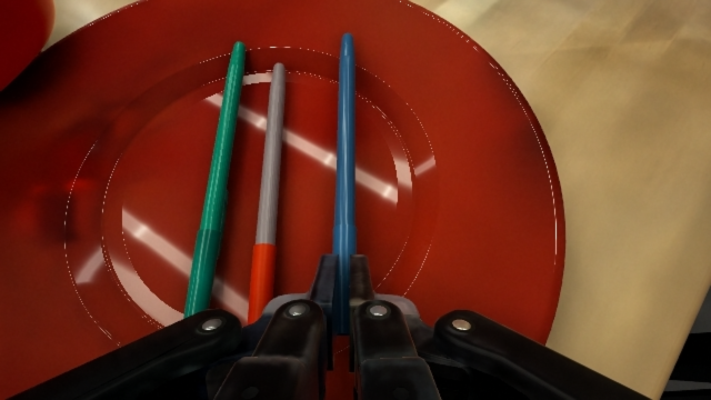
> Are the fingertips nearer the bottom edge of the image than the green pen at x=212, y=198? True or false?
True.
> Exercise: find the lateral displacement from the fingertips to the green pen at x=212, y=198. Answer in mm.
Estimate: 58 millimetres to the left.
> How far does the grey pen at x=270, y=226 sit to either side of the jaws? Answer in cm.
I'd say 3.2 centimetres to the left.
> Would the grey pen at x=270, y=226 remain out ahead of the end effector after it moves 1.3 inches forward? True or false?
false
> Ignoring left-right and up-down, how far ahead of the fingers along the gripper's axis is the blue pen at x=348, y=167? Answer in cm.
Still 2.2 centimetres.
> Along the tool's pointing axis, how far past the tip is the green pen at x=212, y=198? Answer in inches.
Approx. 1.0 inches.
